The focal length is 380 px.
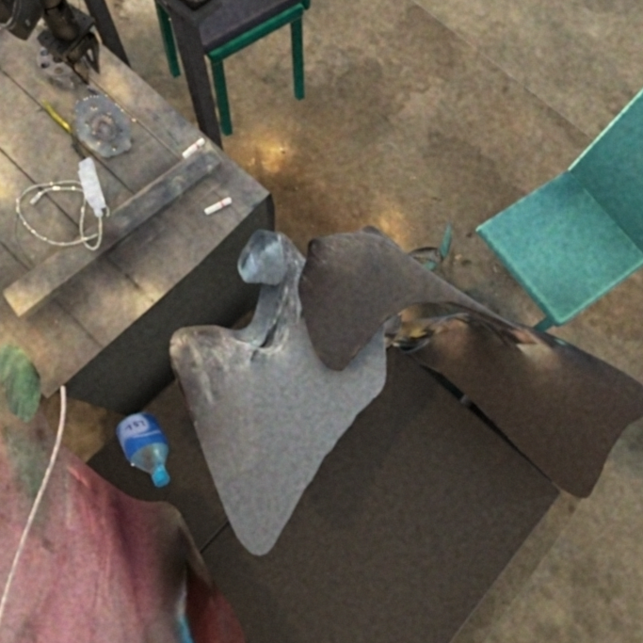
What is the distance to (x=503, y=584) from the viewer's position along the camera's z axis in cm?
110.7

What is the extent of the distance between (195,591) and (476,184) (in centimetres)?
185.4

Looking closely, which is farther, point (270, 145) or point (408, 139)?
point (408, 139)

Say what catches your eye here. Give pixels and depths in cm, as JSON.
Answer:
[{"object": "grey metal machine component", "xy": [106, 122], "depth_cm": 87.6}]

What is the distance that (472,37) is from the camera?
2168 millimetres

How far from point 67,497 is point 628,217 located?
1.72 m

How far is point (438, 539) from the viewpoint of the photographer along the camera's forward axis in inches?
37.25

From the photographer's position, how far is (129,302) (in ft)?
2.60

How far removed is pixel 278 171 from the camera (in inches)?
67.35

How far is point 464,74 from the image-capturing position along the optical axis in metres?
2.07

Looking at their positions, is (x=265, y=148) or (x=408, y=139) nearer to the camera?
(x=265, y=148)

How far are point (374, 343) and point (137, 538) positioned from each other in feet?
2.21

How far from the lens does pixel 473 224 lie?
5.712ft

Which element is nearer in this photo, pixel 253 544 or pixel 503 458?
pixel 253 544

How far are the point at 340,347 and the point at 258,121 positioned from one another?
1388 millimetres

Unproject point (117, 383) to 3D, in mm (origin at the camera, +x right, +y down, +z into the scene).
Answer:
(-520, 179, 933)

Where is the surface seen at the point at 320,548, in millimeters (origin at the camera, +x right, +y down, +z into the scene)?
(-4, 624, 911)

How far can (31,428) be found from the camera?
27.41 inches
